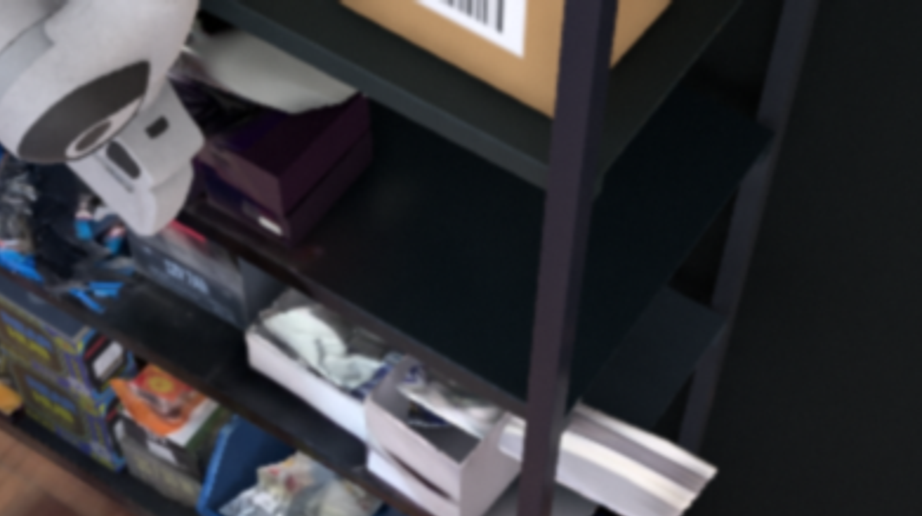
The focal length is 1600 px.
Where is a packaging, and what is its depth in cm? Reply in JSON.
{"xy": [623, 453], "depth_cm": 161.5}
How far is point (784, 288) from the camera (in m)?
1.771
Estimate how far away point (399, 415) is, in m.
1.640
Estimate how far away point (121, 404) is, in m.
2.085
